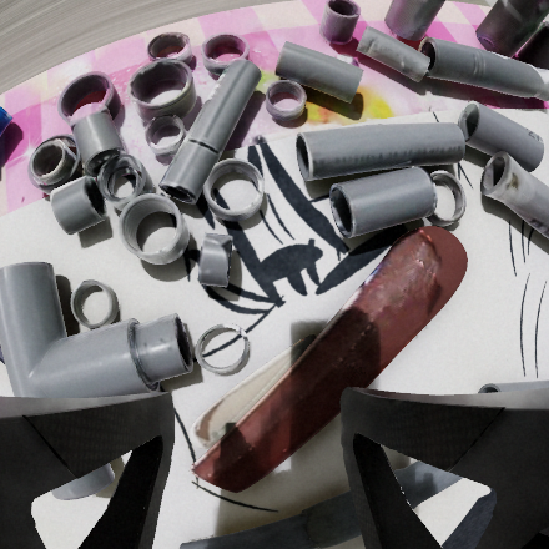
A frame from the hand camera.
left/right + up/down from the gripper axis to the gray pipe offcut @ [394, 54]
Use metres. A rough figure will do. Move 0.09 m to the right and 0.16 m up.
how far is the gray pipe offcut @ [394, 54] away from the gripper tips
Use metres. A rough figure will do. I'd put it at 0.20 m.
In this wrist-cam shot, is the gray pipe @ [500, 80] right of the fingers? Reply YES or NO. YES
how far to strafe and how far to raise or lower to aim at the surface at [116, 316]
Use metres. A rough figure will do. 0.07 m to the left and 0.01 m up.
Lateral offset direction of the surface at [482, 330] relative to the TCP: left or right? Pretty sure it's right.
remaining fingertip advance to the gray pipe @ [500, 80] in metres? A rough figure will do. I'd say 0.09 m.
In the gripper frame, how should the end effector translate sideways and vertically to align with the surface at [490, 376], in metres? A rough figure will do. Aligning the claw with the surface at [490, 376] in the gripper's frame takes 0.14 m to the right and 0.03 m down.
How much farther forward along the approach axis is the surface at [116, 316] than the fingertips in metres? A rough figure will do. About 0.07 m along the axis.
